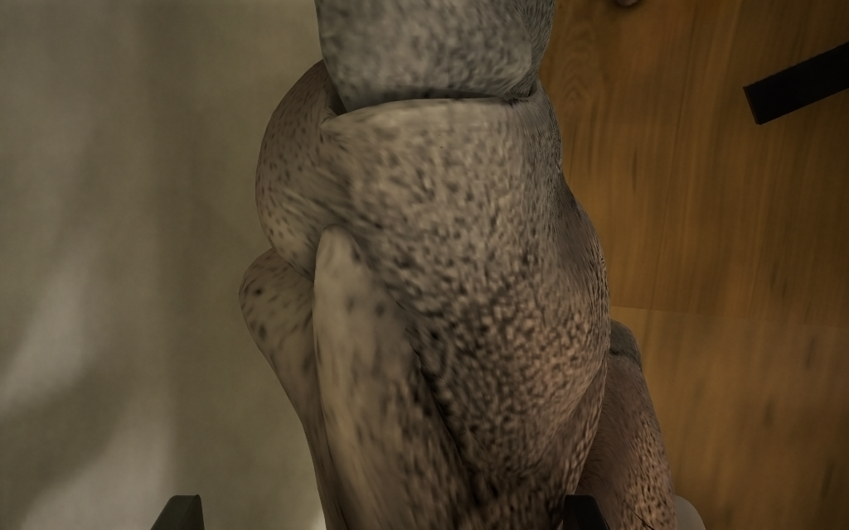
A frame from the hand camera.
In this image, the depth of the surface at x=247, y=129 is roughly 9 inches.
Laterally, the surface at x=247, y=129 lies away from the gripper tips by 2 inches left.
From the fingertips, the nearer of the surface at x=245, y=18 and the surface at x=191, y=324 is the surface at x=191, y=324.
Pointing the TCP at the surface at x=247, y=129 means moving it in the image up.
